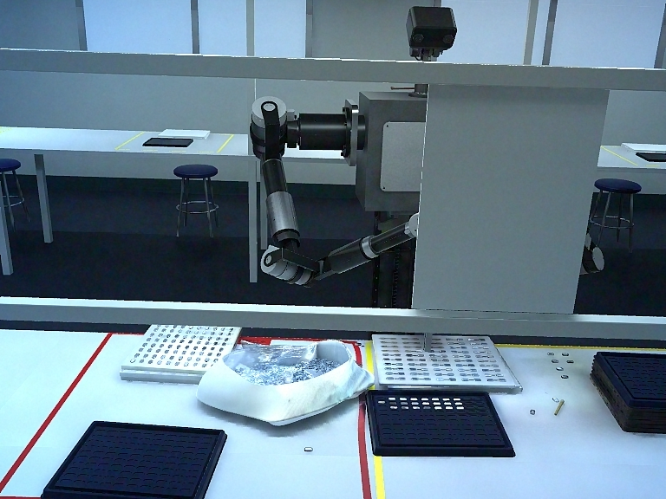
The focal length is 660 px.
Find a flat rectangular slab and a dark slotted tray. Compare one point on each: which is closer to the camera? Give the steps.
Flat rectangular slab: at (411, 370), depth ~ 143.5 cm
Dark slotted tray: at (481, 432), depth ~ 124.3 cm
Comparison: 124.3 < 143.5
Closer to the camera: dark slotted tray
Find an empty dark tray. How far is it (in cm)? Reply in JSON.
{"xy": [626, 377], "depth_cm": 134.8}
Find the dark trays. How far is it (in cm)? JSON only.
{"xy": [640, 422], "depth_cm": 127.1}
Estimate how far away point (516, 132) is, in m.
0.811
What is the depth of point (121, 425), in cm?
123.0
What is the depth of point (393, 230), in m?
1.384
